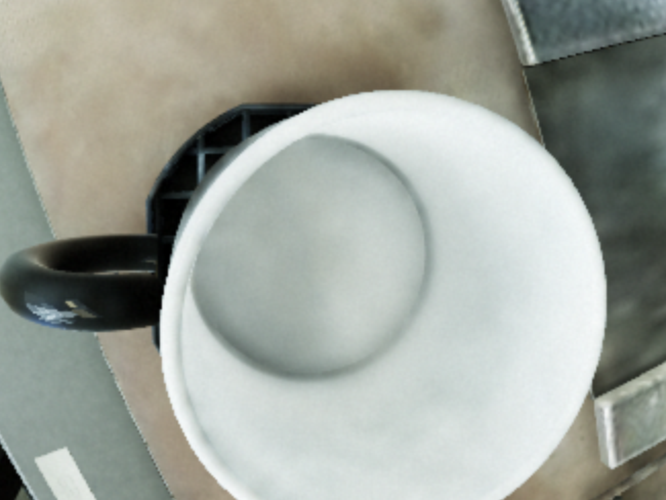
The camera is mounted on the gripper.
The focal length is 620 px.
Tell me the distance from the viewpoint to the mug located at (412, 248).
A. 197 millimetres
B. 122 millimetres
A. 197 millimetres

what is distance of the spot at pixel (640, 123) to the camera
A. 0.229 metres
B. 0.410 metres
A. 0.229 metres

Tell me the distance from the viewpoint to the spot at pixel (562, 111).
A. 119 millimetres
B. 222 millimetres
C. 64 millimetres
B. 222 millimetres

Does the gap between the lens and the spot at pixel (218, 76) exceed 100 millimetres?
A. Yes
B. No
A. Yes

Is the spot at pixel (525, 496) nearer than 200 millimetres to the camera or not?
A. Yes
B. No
B. No

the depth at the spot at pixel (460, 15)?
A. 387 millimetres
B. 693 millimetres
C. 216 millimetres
C. 216 millimetres

